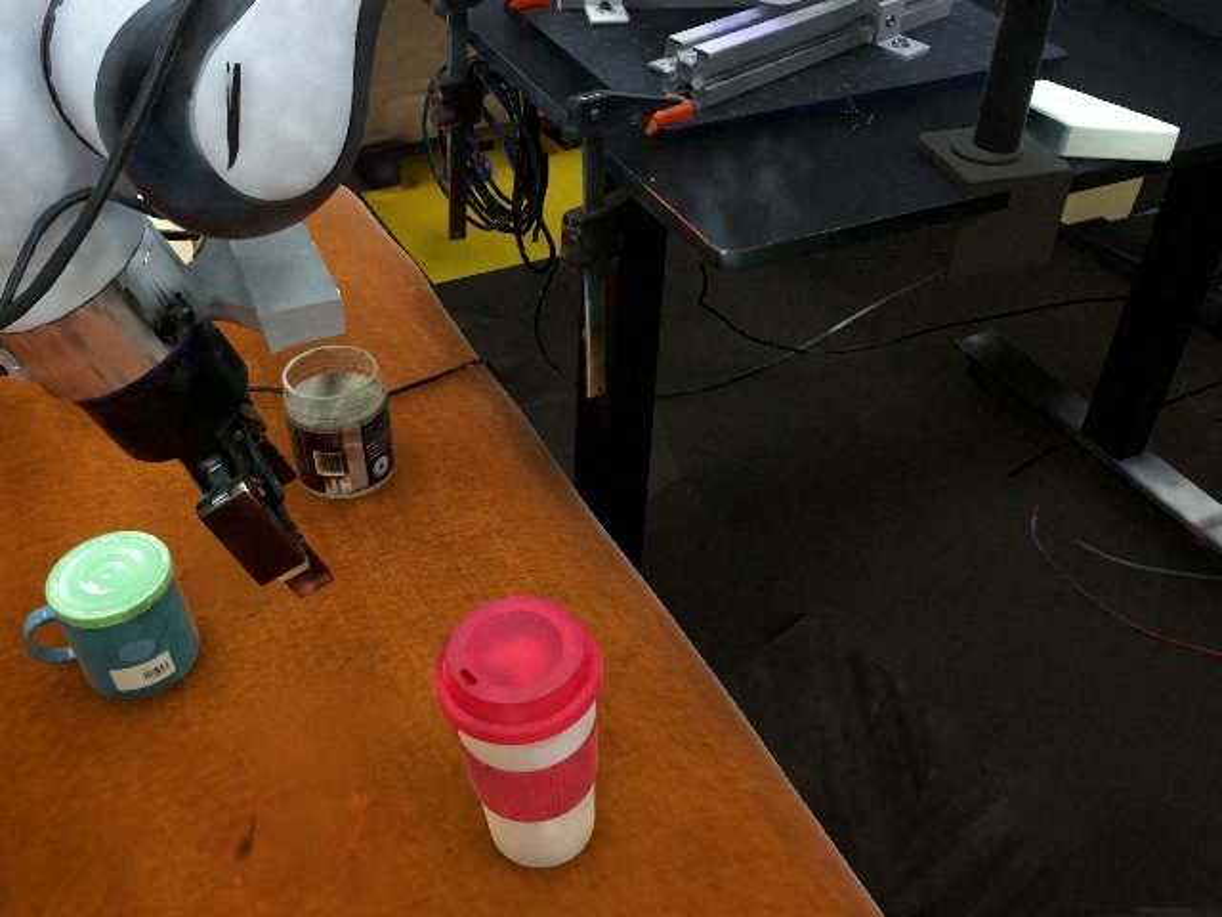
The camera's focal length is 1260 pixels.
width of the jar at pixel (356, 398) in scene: 3 inches
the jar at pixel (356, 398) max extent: 5 inches
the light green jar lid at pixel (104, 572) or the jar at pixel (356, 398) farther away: The jar
